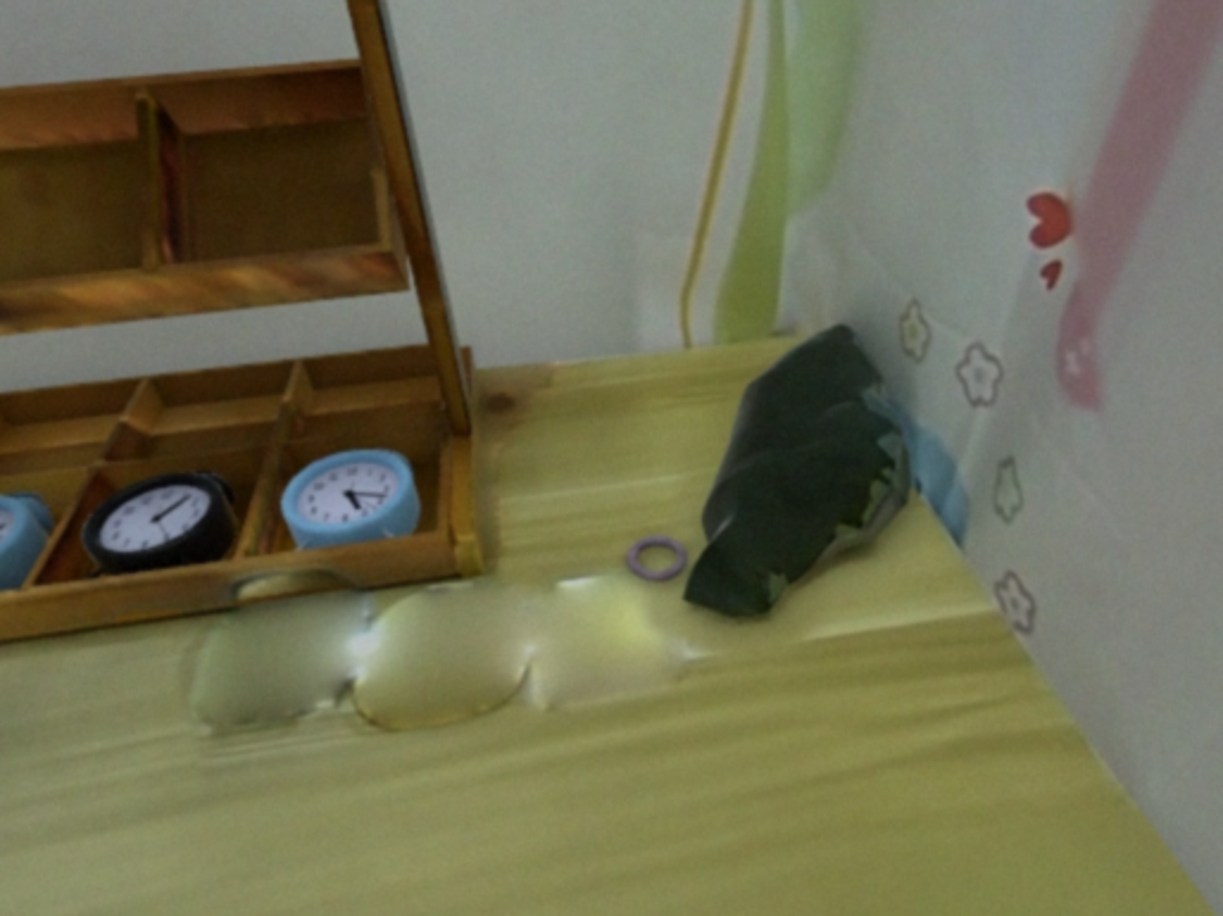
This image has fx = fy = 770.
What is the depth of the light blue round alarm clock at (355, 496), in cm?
50.4
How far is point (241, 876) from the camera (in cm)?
38.1
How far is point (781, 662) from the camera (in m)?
0.46
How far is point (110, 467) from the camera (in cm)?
57.1
